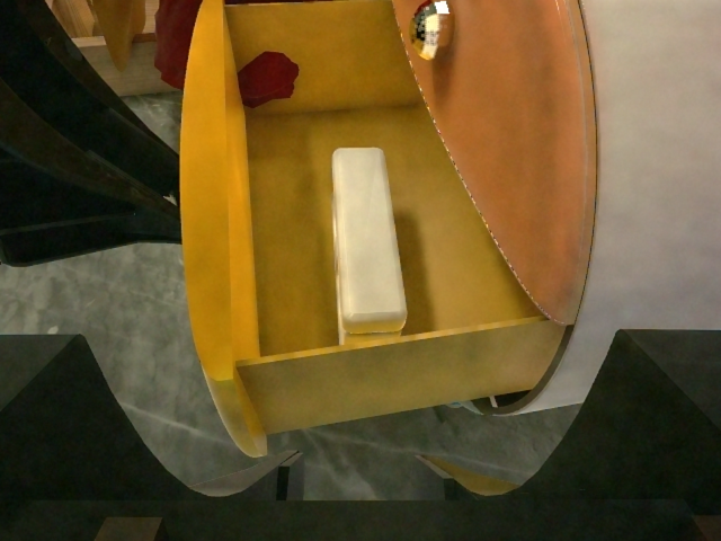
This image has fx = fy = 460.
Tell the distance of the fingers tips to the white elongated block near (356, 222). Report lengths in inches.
about 4.3 in

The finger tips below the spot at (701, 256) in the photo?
yes

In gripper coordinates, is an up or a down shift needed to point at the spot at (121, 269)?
down

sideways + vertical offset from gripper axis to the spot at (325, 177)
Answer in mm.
left: 22 mm, up: 28 mm

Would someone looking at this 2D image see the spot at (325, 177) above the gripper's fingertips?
yes

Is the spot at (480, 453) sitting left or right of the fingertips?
right

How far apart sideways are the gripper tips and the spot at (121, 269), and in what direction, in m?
left: 0.185 m

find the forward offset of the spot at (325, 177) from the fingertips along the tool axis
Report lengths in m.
about 0.182 m

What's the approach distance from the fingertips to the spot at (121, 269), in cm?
about 22.2 cm

